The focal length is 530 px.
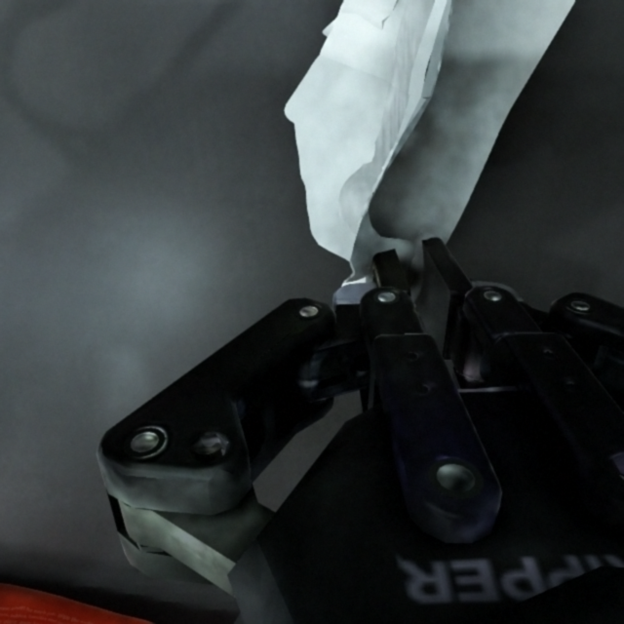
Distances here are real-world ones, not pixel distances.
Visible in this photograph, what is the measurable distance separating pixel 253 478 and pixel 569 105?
0.156m

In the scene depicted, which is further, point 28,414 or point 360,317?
point 28,414

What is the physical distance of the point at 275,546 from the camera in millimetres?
70

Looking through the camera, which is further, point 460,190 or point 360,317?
point 460,190

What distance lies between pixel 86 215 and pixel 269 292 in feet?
0.238

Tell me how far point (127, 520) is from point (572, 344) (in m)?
0.097

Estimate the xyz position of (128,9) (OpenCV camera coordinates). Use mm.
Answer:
(-55, -91, 161)

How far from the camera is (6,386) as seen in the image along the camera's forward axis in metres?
0.232

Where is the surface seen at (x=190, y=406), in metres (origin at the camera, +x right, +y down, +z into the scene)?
(-0.020, 0.016, 0.090)

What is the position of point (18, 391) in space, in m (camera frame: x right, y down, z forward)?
(-0.129, 0.035, 0.234)

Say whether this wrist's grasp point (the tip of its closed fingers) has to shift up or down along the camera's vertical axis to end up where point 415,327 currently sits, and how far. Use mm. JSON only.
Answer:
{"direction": "down", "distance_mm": 18}

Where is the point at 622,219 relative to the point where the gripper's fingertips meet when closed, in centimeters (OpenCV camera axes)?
(8.6, -1.9, 2.7)

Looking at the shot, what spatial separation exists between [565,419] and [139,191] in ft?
0.519

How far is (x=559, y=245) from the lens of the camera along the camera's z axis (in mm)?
201

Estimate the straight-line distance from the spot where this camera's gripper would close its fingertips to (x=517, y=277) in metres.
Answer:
0.065

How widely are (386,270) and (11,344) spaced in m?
0.167

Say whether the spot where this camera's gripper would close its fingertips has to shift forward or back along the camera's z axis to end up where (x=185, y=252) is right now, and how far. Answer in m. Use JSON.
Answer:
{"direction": "forward", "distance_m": 0.033}

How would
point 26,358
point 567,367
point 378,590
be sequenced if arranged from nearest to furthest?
point 378,590
point 567,367
point 26,358

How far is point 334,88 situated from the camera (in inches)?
5.20

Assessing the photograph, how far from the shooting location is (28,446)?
250 millimetres

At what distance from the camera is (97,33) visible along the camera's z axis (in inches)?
6.46

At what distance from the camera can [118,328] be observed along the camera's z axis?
0.218 m

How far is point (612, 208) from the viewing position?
0.635 feet

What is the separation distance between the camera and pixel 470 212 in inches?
7.63

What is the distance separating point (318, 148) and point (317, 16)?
5.5 centimetres

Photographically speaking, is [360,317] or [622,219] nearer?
[360,317]

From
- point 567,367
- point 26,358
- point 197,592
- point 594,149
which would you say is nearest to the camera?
point 567,367
